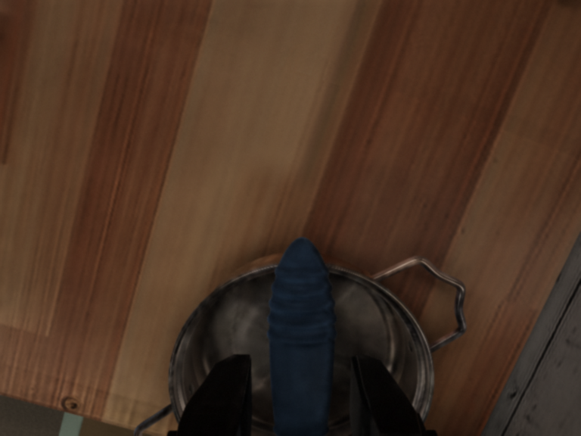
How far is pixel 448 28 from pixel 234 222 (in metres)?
0.109

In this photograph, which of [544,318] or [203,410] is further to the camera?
[544,318]

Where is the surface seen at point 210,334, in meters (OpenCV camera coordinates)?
(-0.034, 0.049, 0.208)

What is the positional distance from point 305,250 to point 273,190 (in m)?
0.043

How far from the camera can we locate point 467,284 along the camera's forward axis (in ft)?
0.674

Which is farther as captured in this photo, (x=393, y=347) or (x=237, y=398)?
(x=393, y=347)

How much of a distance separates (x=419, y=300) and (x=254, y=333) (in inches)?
2.81

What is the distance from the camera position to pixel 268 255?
195mm

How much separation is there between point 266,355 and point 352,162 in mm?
90

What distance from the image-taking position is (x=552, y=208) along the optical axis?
0.649 feet

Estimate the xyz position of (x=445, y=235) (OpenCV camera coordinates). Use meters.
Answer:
(0.063, 0.007, 0.200)

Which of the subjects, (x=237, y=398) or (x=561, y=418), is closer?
(x=237, y=398)

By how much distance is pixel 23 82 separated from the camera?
0.184m

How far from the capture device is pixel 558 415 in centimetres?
18.1

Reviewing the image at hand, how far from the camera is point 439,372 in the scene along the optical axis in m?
0.216

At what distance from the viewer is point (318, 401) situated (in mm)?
163

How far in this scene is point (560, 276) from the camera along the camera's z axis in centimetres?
20.3

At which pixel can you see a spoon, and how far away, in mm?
(290, 305), 157 mm
